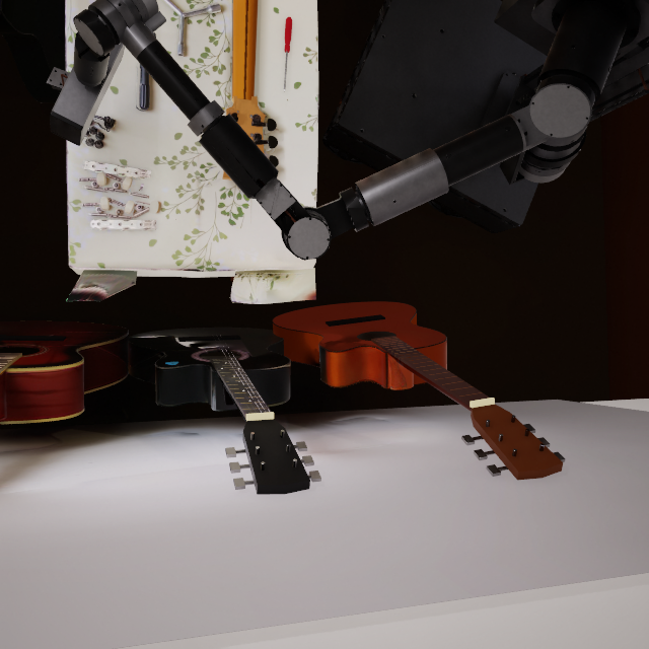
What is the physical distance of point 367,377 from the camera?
5.000 feet

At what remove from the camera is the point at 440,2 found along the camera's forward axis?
1.66m

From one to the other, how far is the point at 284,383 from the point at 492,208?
703 millimetres

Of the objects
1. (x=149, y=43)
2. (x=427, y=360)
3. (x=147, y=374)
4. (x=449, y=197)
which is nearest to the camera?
(x=149, y=43)

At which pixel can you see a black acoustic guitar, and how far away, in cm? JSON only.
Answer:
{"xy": [181, 355], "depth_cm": 150.0}

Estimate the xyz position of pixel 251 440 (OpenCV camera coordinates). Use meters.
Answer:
(-0.109, 0.174, 1.005)

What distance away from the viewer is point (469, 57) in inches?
65.98

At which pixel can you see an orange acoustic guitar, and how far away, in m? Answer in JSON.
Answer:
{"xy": [384, 339], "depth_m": 1.527}

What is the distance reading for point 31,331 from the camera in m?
1.58

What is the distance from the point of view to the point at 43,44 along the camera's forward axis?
58.46 inches

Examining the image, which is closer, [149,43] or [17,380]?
[149,43]

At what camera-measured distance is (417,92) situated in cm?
163.4

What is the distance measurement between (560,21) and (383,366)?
74.3cm

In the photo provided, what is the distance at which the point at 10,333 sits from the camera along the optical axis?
1.54m

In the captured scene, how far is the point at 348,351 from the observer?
1487 mm

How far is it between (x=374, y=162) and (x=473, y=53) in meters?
0.37

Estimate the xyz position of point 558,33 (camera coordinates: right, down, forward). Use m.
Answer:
(0.348, -0.433, 0.997)

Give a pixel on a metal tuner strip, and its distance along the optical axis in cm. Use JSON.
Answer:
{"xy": [102, 167], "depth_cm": 113.6}

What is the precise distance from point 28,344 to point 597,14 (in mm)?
1231

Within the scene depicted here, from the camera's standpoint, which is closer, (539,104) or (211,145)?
(211,145)
